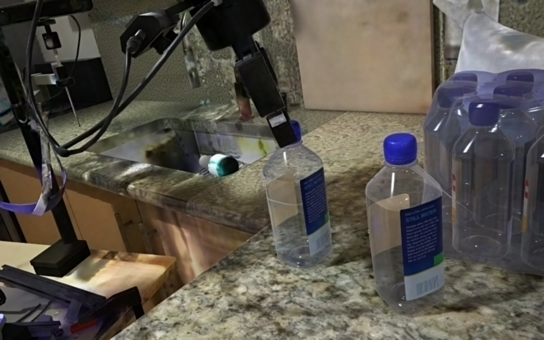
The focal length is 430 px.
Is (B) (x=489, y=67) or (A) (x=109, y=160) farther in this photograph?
(A) (x=109, y=160)

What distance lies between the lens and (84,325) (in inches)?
26.73

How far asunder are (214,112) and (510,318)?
1165 millimetres

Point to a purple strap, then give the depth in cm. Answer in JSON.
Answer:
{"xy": [32, 208], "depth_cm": 78.2}

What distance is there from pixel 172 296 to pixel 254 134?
0.756 metres

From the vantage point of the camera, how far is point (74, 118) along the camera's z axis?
5.769ft

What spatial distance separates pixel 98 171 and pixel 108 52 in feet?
3.487

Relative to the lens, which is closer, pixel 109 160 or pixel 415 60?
pixel 415 60

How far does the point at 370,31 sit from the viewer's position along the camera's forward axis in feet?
3.471

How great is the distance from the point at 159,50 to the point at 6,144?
4.407ft

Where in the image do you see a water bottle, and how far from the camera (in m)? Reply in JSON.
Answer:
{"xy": [458, 165], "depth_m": 0.469}

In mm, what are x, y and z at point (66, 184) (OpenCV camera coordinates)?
(-608, 43, 1270)

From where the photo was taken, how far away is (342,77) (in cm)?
115.8

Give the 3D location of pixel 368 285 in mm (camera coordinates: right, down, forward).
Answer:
(110, 131, 492)

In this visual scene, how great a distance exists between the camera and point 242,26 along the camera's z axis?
1.392ft

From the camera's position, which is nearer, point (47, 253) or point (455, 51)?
point (47, 253)

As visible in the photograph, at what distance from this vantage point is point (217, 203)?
30.11 inches

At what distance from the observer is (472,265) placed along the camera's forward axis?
494 mm

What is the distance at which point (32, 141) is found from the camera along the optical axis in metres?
0.823
